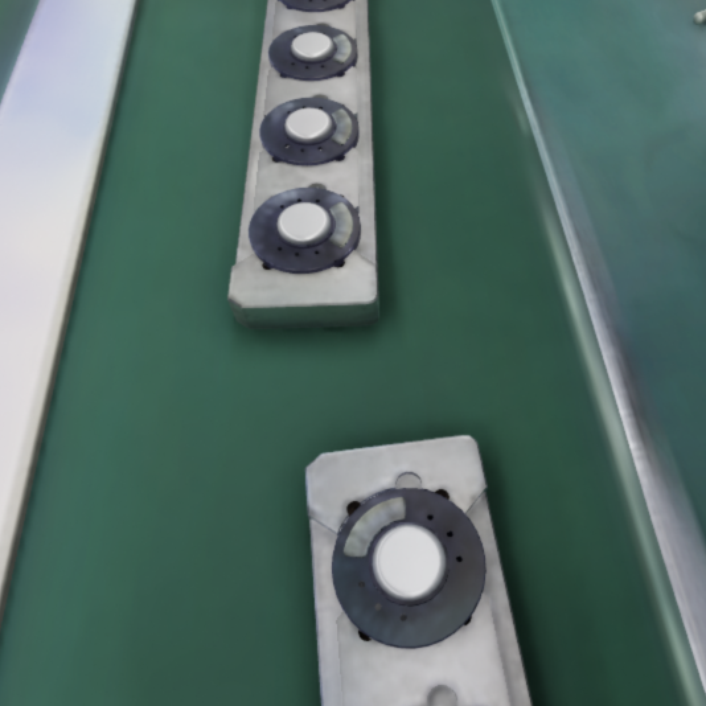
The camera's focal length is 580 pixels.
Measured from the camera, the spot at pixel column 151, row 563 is 0.157 metres away.
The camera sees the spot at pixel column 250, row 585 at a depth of 0.152 metres.
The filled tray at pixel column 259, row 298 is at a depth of 0.184 metres.
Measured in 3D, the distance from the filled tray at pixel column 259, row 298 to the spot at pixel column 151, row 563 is 0.081 metres.
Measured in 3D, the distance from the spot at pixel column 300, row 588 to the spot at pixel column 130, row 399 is 0.079 metres.
